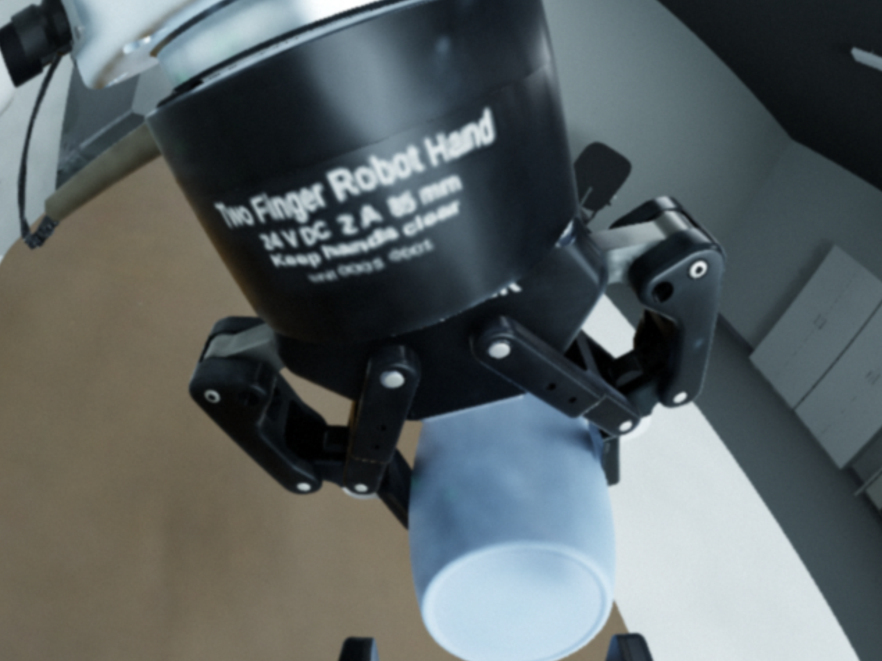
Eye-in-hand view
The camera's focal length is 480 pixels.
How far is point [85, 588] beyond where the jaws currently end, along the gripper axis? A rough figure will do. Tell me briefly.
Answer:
Approximately 13 cm.
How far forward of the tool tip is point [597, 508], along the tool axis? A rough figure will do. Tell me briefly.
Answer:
Around 4 cm to go.
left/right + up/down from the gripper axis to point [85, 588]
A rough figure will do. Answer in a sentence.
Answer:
Shift 30 cm left and 15 cm down.
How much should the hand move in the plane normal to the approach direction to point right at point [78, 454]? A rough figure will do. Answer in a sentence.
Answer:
Move 36 cm left and 9 cm down.
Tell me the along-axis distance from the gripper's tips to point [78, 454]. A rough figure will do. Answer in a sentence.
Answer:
That'd be 22 cm.
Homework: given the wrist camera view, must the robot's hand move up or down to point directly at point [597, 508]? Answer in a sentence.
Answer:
Shift up, then it points at point [597, 508].
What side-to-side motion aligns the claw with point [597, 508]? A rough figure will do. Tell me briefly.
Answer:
For point [597, 508]: 3 cm right.
